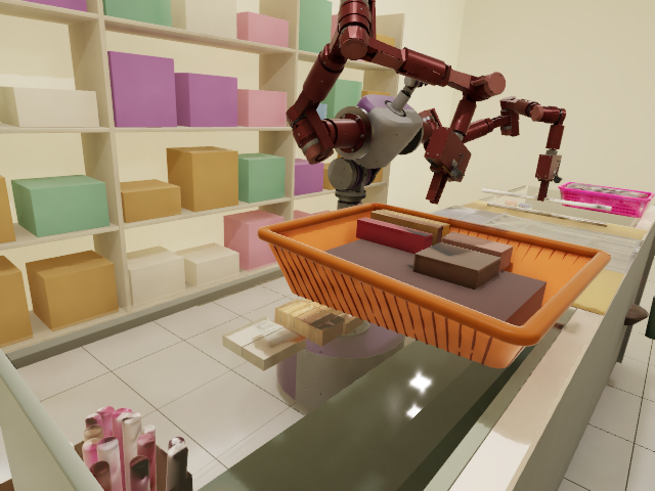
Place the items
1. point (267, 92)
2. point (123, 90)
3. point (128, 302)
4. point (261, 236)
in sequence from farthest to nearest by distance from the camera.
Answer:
point (267, 92) > point (128, 302) > point (123, 90) > point (261, 236)

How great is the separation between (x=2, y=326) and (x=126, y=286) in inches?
21.42

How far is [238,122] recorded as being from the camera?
8.941ft

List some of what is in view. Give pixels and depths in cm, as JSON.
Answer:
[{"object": "orange crate", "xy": [311, 235], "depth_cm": 94.8}]

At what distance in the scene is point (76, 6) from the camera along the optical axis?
1.851 metres

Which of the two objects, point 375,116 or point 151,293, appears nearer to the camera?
point 375,116

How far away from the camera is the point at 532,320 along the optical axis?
52.8 cm

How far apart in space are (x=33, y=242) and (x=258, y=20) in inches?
66.92

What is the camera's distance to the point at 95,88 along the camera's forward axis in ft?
6.718

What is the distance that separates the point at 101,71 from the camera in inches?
77.58

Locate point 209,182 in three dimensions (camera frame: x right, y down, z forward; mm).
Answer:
(-697, -371, 2560)

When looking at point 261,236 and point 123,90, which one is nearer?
point 261,236

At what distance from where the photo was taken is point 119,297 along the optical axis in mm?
2367

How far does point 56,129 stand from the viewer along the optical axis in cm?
187.8

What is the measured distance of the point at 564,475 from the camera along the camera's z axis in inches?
61.00

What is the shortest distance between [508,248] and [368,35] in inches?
22.22

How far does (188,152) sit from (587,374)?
214.1cm

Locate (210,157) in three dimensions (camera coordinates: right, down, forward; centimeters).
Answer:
(-68.1, -51.4, 252.3)
